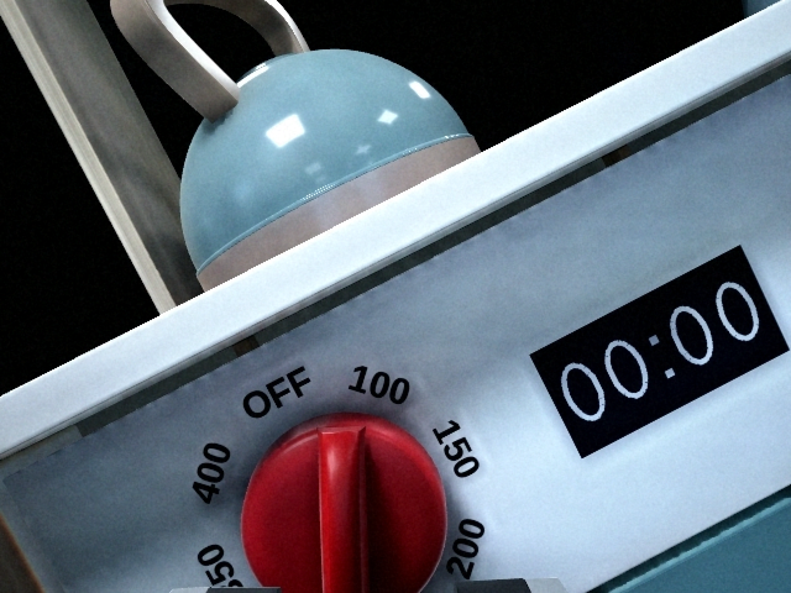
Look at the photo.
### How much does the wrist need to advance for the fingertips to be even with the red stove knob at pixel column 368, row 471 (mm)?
about 21 mm

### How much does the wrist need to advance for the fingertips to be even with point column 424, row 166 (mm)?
about 113 mm

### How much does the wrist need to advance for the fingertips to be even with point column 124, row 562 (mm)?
about 30 mm

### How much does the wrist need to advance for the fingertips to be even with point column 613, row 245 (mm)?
about 30 mm

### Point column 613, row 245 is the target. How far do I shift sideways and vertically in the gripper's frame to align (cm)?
right 4.8 cm / up 5.8 cm

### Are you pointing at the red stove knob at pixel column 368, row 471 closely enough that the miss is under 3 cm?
yep

